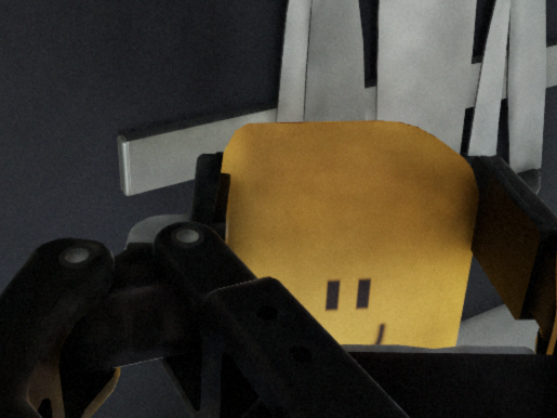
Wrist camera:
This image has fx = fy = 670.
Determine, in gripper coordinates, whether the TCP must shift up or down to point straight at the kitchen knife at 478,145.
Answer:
down
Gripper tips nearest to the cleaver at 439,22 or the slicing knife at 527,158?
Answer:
the cleaver
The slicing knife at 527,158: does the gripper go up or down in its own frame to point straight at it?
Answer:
down
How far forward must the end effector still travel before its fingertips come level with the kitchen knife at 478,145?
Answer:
29.5 cm
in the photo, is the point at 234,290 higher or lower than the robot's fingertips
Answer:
lower
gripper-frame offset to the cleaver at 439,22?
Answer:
right by 10.3 cm, down by 1.7 cm, forward by 25.4 cm
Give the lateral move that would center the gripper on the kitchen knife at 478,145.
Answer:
right by 15.6 cm
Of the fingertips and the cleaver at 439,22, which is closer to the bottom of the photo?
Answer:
the fingertips
